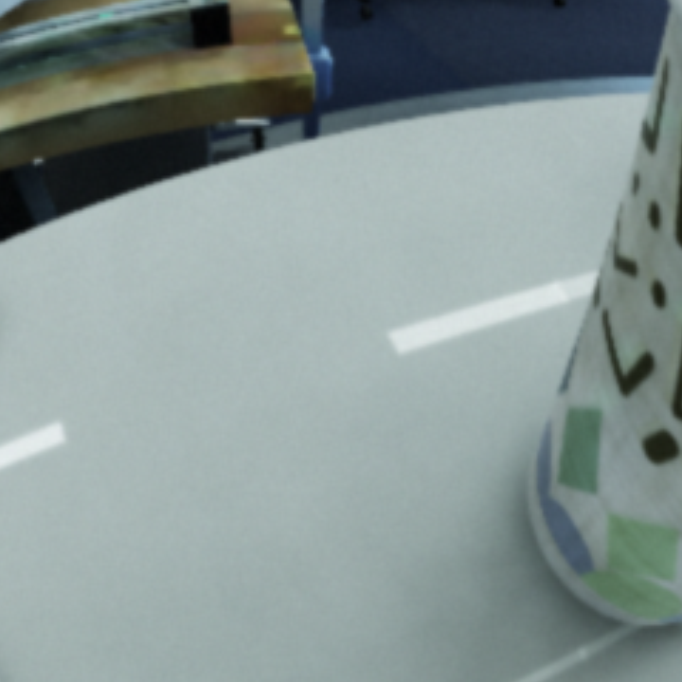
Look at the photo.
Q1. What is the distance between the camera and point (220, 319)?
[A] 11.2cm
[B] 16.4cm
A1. [B] 16.4cm

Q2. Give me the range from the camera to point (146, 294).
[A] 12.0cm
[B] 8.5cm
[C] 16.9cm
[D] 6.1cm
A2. [C] 16.9cm

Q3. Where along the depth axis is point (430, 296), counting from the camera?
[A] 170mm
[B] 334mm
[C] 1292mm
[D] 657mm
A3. [A] 170mm

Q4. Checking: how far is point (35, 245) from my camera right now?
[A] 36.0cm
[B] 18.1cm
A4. [B] 18.1cm

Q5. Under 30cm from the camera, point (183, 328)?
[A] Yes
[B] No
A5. [A] Yes

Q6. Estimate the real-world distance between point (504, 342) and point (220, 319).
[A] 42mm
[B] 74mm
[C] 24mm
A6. [B] 74mm

